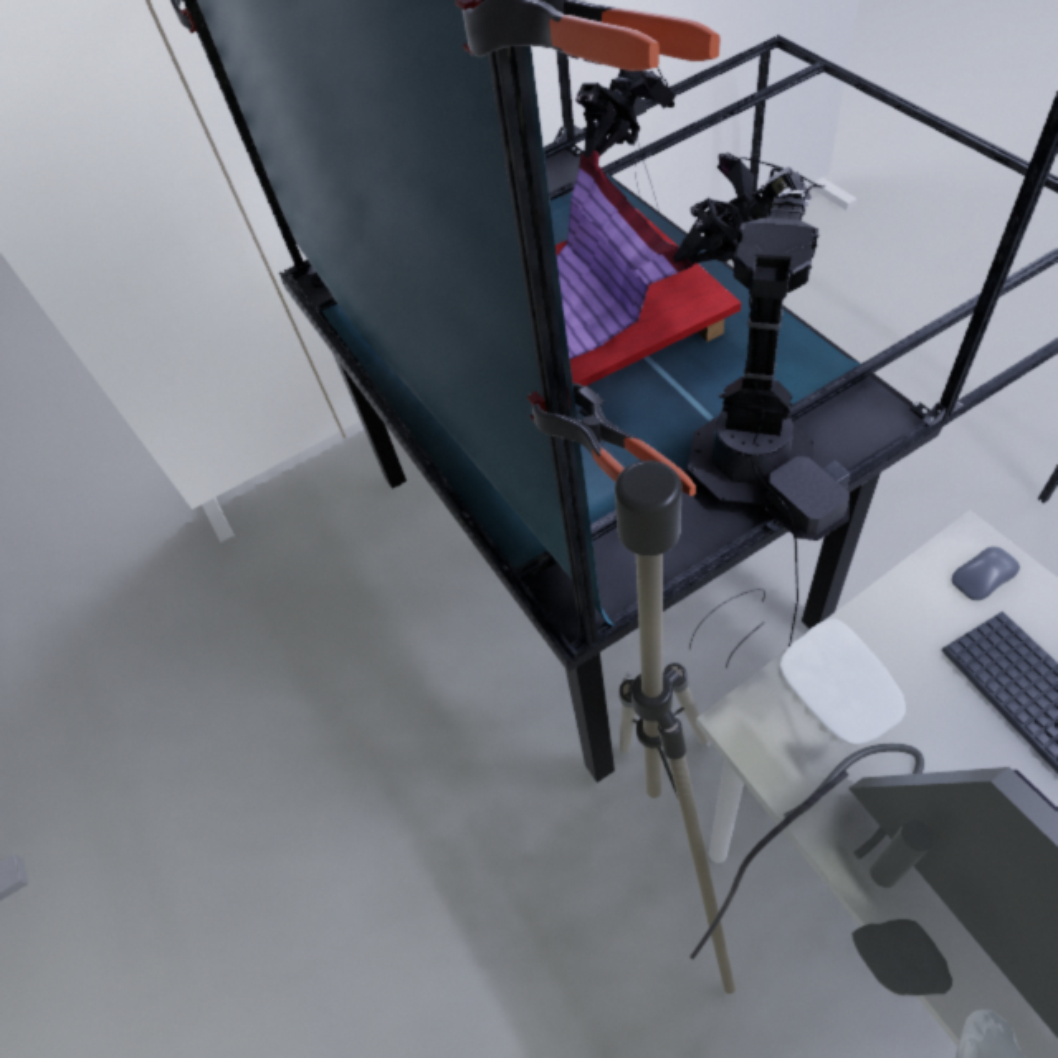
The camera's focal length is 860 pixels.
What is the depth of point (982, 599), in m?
1.330
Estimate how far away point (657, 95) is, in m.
1.590
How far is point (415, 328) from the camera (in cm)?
134.0
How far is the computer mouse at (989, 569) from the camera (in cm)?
132.5
